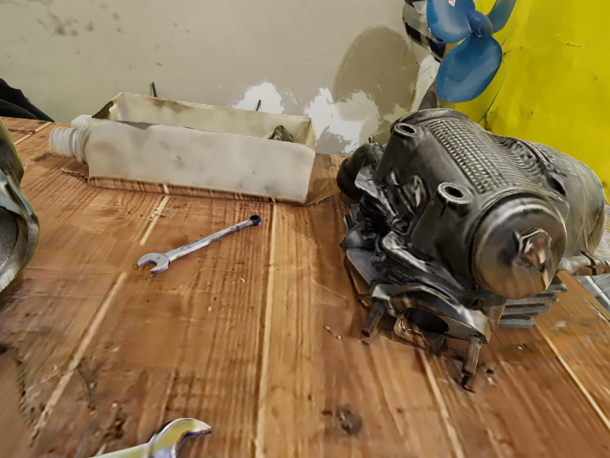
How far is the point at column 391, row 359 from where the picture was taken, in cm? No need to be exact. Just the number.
25
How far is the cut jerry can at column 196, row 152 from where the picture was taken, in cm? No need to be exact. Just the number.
37
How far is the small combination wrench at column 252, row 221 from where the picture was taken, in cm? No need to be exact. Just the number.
35
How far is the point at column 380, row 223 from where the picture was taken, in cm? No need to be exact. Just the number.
29
